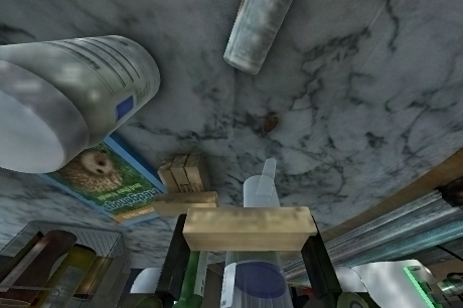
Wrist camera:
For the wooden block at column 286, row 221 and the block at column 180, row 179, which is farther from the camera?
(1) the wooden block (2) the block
2
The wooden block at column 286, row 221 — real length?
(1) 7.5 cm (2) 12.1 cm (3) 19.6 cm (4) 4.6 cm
1
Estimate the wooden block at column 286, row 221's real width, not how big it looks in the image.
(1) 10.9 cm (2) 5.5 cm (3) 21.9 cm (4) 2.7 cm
4
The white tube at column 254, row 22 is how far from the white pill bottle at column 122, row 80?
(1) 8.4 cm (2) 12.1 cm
1
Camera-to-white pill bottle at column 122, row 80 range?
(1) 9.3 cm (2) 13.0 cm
1
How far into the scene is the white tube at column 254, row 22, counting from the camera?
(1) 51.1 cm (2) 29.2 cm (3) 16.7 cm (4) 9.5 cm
4
